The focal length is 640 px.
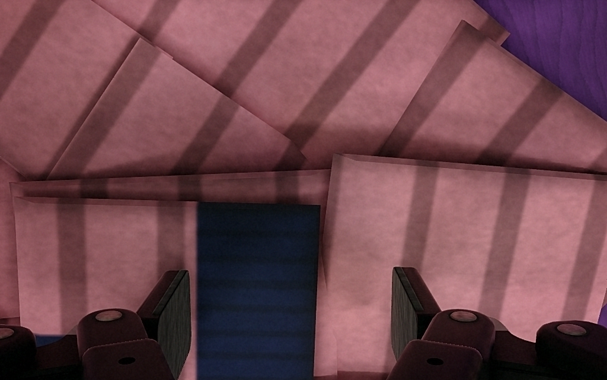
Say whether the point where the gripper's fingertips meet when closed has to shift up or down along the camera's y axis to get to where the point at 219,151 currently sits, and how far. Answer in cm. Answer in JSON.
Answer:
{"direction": "up", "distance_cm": 4.0}

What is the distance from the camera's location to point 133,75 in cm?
16.9

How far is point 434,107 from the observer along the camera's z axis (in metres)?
0.19

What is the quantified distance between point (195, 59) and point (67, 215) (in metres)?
0.05

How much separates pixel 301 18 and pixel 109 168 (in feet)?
0.22

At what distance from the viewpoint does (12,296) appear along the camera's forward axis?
7.89 inches

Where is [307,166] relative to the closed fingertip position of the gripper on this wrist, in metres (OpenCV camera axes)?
(0.005, -0.036, 0.021)

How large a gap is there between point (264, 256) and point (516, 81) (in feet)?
0.28

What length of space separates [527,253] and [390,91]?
0.06 meters

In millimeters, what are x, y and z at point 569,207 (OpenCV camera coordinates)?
(74, 5, 178)

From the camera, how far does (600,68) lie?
0.19 meters

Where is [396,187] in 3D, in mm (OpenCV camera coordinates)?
(25, -1, 171)

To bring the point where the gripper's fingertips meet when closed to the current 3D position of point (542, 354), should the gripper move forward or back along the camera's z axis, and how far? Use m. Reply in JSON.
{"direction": "back", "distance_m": 0.057}

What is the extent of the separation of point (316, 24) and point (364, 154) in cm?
4.2

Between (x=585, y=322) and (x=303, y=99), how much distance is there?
98 mm

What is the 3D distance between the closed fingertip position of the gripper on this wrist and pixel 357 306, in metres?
0.02

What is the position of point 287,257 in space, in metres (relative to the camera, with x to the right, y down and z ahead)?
(-0.004, 0.018, 0.171)

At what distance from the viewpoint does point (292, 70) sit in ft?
0.59

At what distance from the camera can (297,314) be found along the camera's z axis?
17.4cm

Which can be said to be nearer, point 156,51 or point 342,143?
point 156,51

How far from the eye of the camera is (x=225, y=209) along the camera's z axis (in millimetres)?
168

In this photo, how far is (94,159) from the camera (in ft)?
0.57

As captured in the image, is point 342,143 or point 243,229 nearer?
point 243,229

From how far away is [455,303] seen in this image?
0.602 feet
